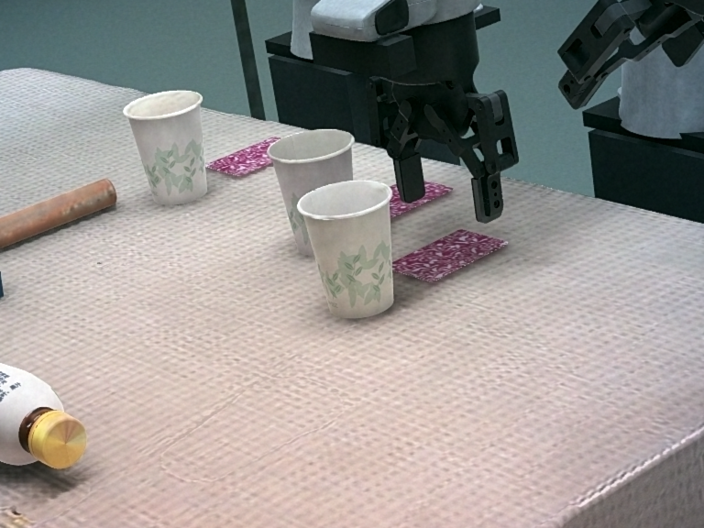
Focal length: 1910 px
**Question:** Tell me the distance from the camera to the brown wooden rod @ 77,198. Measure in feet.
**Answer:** About 6 feet.

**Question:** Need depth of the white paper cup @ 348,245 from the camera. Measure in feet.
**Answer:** About 5 feet.

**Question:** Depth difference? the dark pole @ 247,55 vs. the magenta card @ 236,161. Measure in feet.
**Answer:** About 4 feet.

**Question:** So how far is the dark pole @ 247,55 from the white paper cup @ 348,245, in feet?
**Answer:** About 5 feet.

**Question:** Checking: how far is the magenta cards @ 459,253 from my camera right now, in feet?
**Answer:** About 5 feet.

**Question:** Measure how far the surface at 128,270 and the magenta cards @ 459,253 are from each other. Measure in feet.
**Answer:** About 1 foot.

